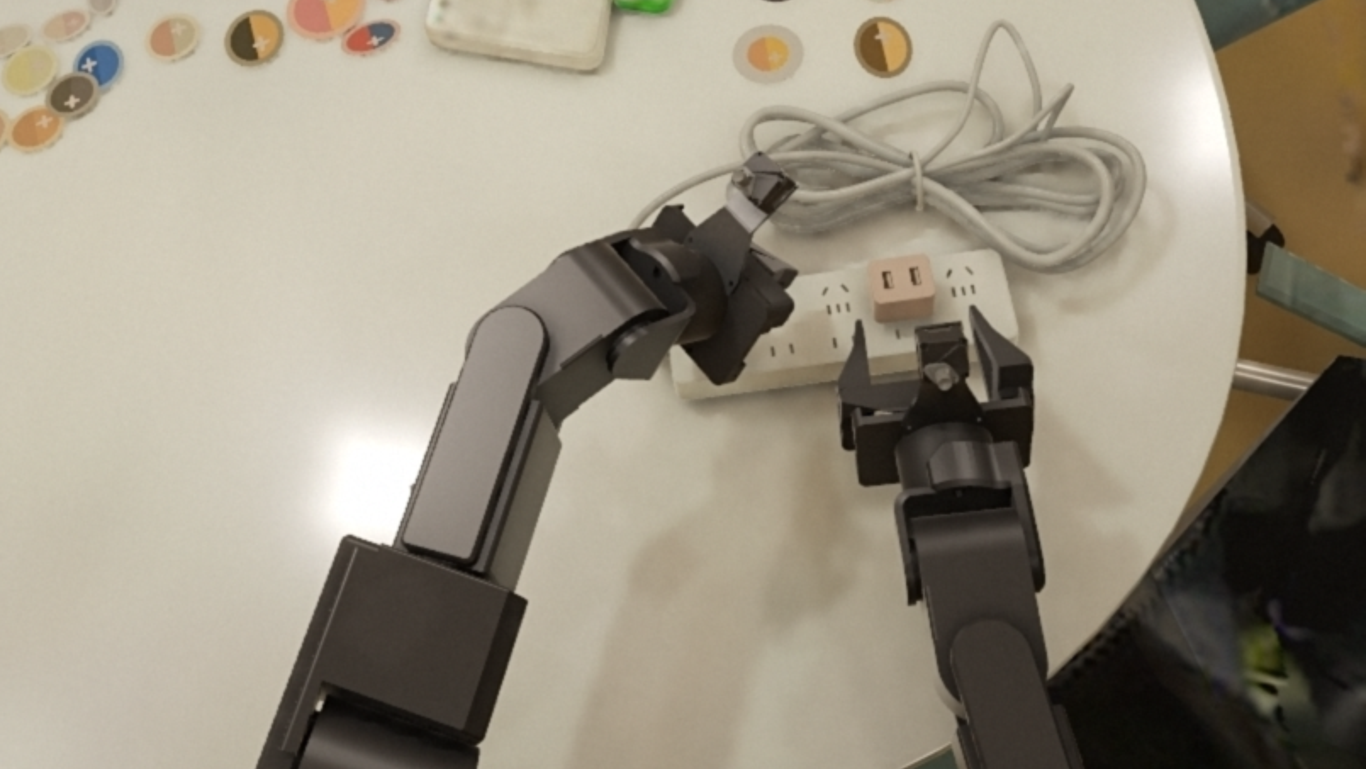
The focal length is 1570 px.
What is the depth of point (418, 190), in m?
1.208
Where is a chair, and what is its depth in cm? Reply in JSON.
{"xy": [1297, 292], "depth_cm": 116.8}
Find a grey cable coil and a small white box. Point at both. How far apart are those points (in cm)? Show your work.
Grey cable coil: at (990, 160), depth ≈ 107.0 cm
Small white box: at (548, 16), depth ≈ 123.5 cm
Offset in the image plane ≈ 32.1 cm
Depth offset = 123.5 − 107.0 = 16.5 cm
Total distance = √(offset in the image plane² + depth offset²) = √(32.1² + 16.5²) = 36.1 cm
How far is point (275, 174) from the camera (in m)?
1.244
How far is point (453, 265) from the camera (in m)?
1.169
